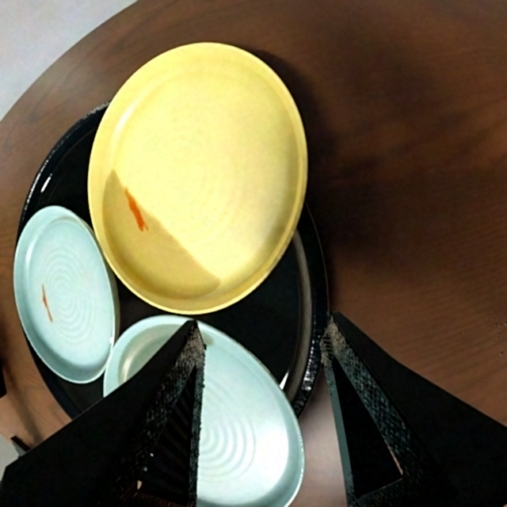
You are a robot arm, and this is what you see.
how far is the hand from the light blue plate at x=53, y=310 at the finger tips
0.266 m
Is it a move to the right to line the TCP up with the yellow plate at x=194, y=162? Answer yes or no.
no
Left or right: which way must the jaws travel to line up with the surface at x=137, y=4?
left
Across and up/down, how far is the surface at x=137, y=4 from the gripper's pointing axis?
left by 0.163 m, up by 0.253 m
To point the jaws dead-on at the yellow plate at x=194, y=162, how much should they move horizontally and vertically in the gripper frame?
left by 0.041 m, up by 0.038 m
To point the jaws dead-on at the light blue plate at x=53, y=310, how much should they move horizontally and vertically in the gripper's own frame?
left by 0.225 m, down by 0.101 m
